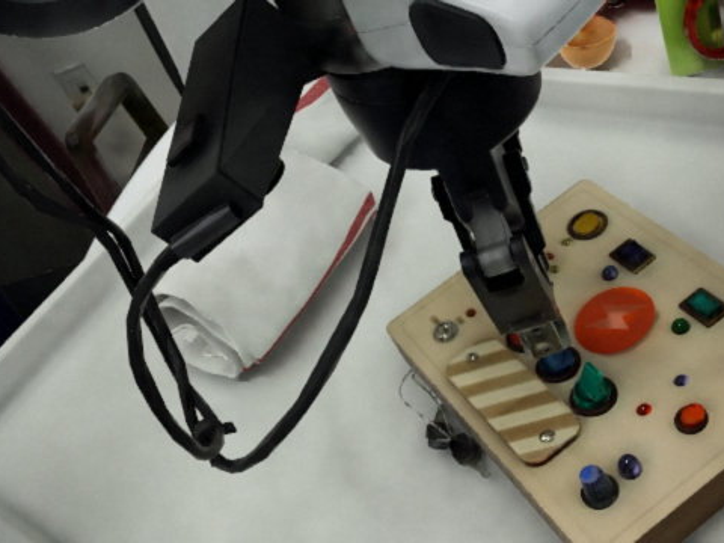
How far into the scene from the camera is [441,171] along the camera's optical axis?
13.77 inches

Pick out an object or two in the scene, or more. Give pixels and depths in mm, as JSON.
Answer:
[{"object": "chair", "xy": [124, 91], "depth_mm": 1424}]

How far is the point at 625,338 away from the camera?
0.453m

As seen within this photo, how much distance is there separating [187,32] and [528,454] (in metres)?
1.186

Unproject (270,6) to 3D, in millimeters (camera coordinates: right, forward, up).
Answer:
(-38, 384, 109)

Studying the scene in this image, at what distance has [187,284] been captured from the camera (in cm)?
57.4

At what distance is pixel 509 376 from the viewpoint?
462 millimetres

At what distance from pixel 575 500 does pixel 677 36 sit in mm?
340

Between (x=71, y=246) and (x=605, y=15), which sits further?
(x=71, y=246)

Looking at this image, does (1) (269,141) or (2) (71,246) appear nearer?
(1) (269,141)

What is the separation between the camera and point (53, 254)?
2.035 m

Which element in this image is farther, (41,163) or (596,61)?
(596,61)

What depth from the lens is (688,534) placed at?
0.403 m

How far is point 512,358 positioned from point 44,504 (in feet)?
1.051

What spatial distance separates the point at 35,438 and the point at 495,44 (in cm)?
48.8

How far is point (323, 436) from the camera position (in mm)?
535

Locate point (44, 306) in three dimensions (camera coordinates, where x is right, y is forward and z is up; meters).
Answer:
(-0.235, 0.697, -0.026)

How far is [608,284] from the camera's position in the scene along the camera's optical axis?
0.481m
